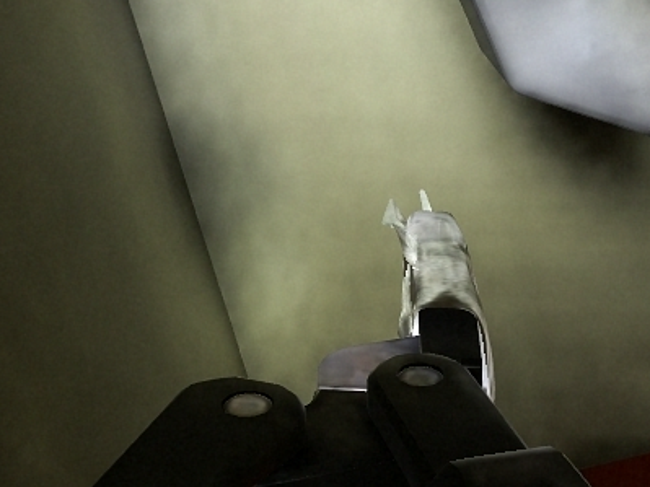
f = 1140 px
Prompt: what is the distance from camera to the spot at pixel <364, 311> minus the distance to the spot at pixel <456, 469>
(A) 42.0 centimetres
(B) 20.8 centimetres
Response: B

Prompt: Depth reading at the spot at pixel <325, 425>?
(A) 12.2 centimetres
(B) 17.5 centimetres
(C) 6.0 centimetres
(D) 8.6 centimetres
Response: A

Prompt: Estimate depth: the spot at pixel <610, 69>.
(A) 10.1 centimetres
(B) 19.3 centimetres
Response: B

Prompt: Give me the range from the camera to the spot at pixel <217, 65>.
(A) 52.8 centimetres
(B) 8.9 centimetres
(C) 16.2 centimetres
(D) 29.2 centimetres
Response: D

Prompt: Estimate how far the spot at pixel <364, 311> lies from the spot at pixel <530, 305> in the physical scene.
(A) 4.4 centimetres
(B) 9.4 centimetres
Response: A

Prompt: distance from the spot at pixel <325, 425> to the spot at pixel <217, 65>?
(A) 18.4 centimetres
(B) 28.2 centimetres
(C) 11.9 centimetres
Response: A

